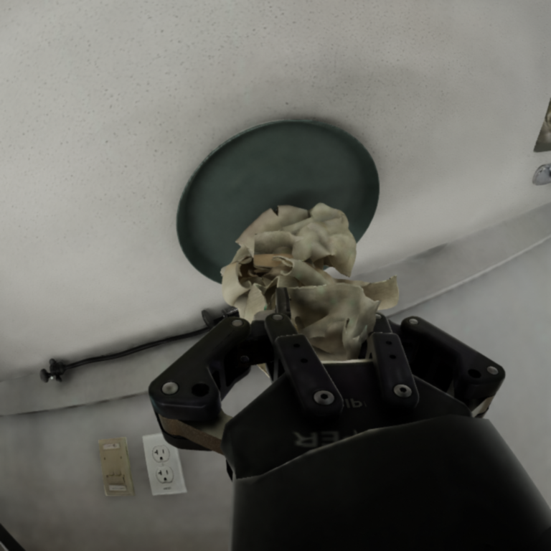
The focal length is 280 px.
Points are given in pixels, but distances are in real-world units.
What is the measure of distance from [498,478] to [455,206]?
0.543 meters

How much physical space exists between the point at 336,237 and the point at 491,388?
6.44 inches

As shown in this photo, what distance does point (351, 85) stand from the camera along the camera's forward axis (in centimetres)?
23.8

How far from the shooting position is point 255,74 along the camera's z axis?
0.690 ft

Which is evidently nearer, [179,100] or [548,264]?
[179,100]

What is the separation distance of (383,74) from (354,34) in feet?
0.193

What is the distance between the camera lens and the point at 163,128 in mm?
226

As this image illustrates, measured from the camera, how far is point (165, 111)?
21.4 cm

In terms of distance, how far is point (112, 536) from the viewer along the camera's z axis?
28.7 cm

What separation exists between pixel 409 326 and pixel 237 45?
0.252 metres

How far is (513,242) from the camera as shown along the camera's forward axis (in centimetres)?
50.4

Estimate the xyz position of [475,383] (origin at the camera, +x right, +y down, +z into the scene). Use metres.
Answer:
(0.073, 0.040, 0.079)

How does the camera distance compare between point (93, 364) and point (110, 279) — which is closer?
point (110, 279)

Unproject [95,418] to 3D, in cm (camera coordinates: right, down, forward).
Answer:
(-36.4, 29.0, 43.3)

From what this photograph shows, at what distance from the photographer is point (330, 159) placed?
30.0 cm

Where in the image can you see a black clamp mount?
[59,369]

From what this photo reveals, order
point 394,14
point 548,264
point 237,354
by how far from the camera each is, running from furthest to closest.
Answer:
1. point 548,264
2. point 394,14
3. point 237,354

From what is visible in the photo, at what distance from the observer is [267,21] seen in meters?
0.171
